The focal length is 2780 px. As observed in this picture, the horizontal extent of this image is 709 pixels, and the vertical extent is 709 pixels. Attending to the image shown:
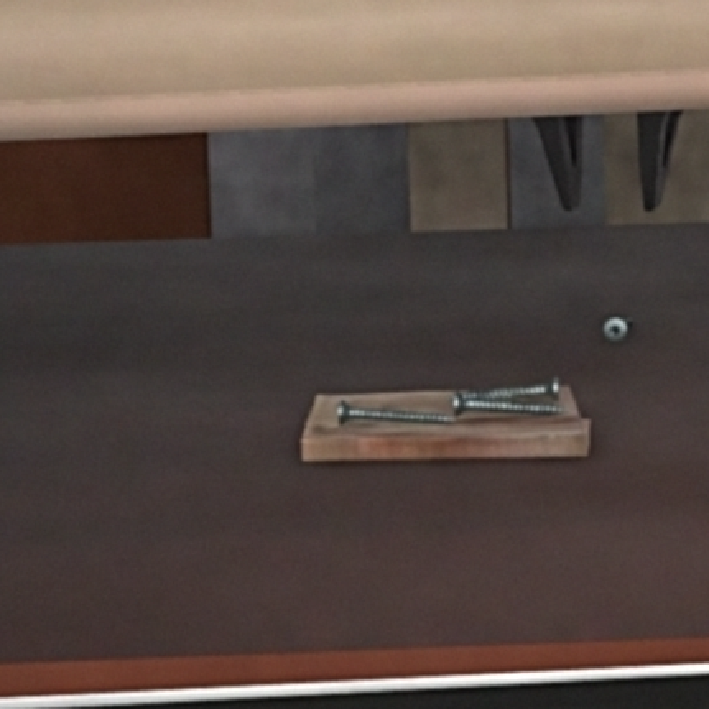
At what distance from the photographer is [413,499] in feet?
2.489

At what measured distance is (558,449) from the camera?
31.57 inches

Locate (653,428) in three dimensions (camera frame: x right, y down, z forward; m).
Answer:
(0.090, 0.022, 0.838)

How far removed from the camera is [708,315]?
1.037 metres

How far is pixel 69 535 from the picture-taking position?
0.733 metres

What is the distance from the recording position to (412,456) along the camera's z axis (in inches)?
31.76

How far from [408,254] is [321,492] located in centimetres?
46.2

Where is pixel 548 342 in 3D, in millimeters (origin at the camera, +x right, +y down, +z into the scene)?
(69, -4, 990)

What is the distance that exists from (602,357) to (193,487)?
8.69 inches

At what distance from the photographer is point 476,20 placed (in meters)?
0.536

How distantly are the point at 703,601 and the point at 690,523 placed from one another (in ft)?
0.246

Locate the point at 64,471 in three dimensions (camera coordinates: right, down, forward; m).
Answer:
(-0.083, 0.034, 0.811)

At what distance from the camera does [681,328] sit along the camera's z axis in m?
1.010

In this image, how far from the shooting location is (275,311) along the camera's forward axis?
1081 millimetres

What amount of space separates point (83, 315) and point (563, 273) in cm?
20.2

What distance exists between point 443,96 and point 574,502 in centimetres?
22.7

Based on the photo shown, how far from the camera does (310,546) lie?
0.711 m
